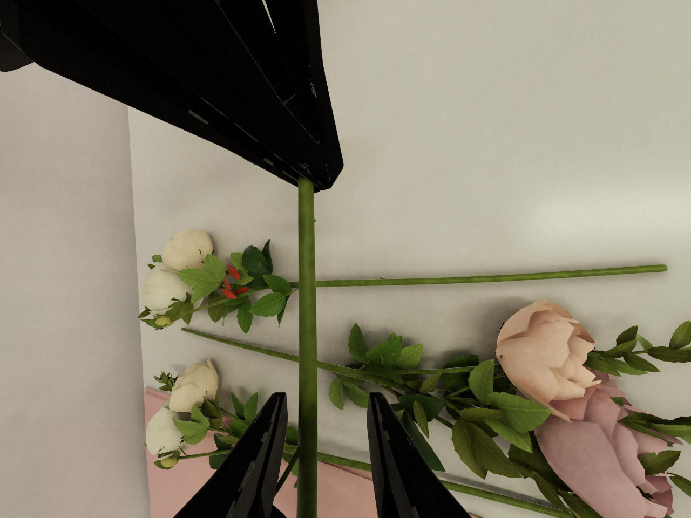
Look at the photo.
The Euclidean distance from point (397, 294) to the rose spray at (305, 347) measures 164 mm.
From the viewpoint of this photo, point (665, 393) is 165 mm away.
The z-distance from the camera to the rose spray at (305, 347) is 88 mm.
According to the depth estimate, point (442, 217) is 220 mm from the camera.
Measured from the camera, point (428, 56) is 219 mm away.
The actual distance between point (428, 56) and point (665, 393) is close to 291 mm.
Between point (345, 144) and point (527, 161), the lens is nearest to point (527, 161).
